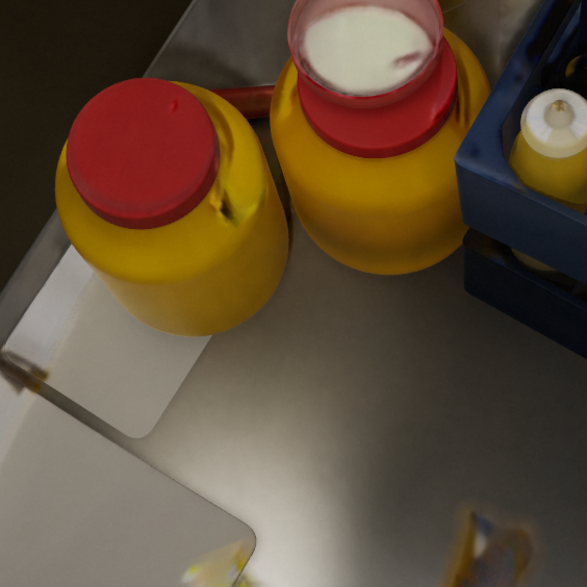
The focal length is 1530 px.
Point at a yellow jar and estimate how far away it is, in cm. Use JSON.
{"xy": [248, 262], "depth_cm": 111.0}
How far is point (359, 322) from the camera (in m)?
1.22
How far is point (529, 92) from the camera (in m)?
0.97
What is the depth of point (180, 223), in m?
1.05
